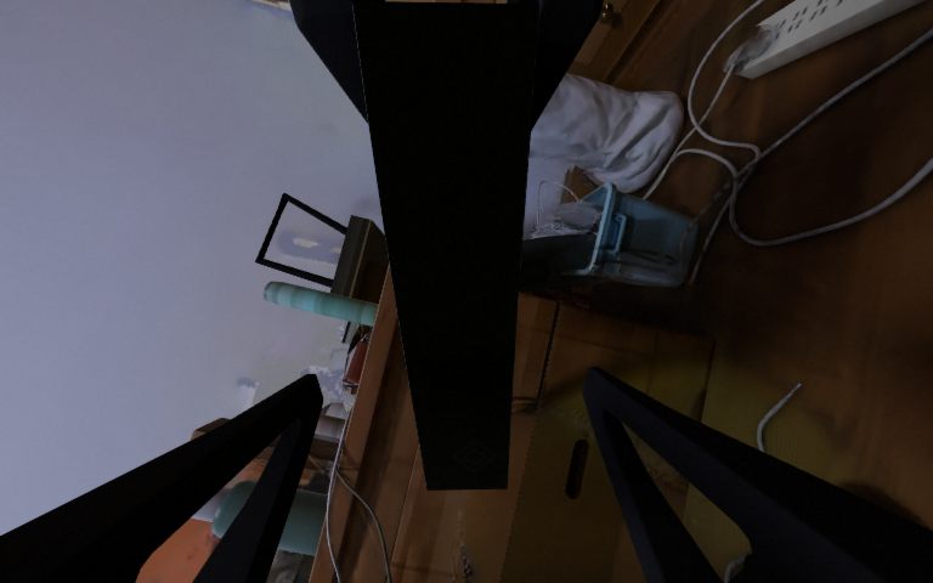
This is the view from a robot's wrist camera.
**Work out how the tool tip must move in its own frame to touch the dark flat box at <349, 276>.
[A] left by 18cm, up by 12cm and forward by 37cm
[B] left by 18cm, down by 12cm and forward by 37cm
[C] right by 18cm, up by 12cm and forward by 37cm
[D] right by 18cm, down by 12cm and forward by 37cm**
[B] left by 18cm, down by 12cm and forward by 37cm

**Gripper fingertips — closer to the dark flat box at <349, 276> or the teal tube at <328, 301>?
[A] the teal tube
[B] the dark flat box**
[A] the teal tube

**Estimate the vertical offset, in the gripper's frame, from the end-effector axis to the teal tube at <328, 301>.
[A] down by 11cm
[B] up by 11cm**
[A] down by 11cm

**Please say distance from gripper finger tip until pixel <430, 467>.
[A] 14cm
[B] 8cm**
[B] 8cm

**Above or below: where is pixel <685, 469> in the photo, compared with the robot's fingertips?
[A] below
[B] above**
[A] below

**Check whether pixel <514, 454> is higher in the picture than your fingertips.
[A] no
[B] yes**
[A] no

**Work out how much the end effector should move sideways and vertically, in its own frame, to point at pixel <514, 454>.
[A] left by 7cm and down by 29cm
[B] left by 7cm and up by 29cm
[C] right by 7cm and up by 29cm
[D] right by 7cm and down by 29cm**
[D] right by 7cm and down by 29cm

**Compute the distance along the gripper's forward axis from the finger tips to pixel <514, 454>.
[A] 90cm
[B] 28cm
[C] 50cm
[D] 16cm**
[D] 16cm

